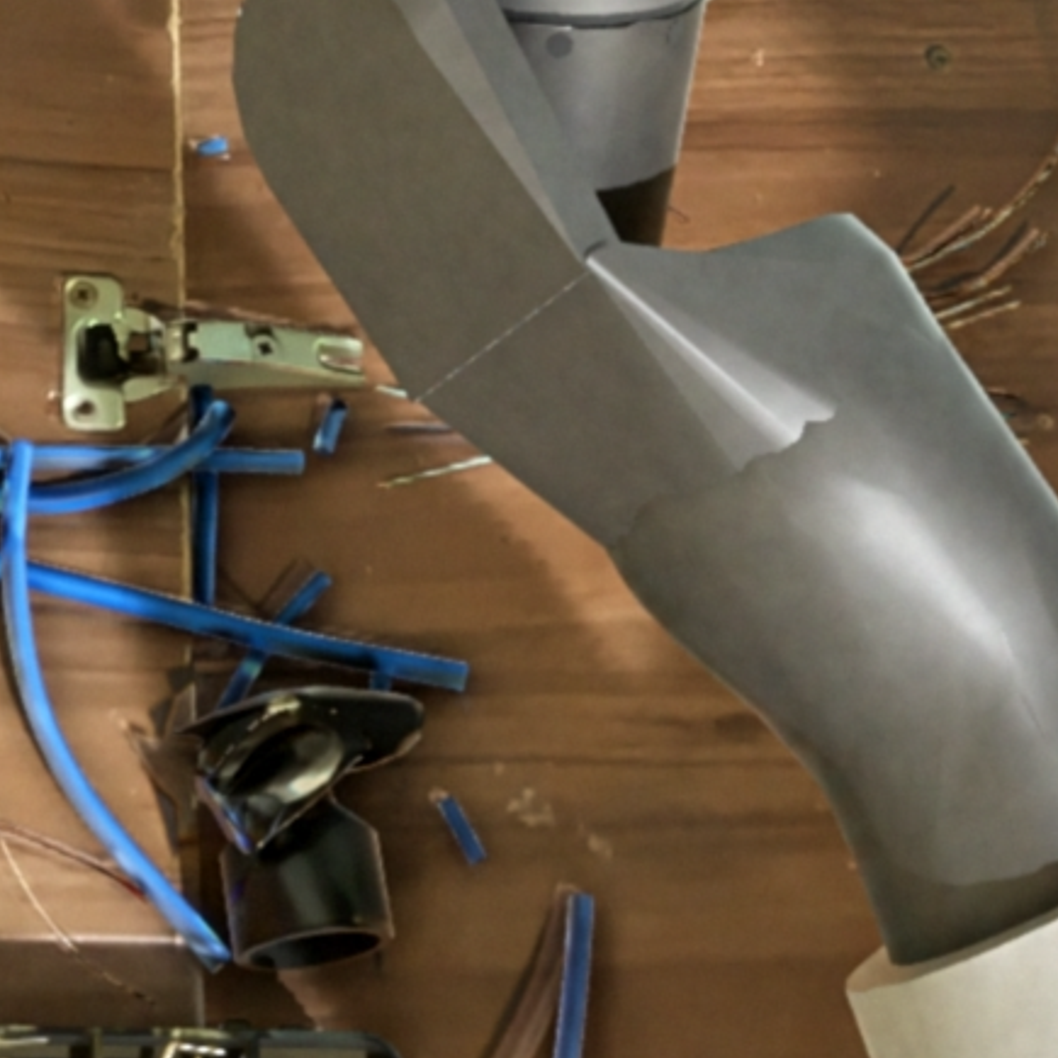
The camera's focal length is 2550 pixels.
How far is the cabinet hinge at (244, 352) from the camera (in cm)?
67.8
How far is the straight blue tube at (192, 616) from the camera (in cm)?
62.6
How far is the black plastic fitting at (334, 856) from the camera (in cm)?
58.9
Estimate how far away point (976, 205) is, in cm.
68.3
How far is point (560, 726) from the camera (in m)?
0.626
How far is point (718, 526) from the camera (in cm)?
41.1
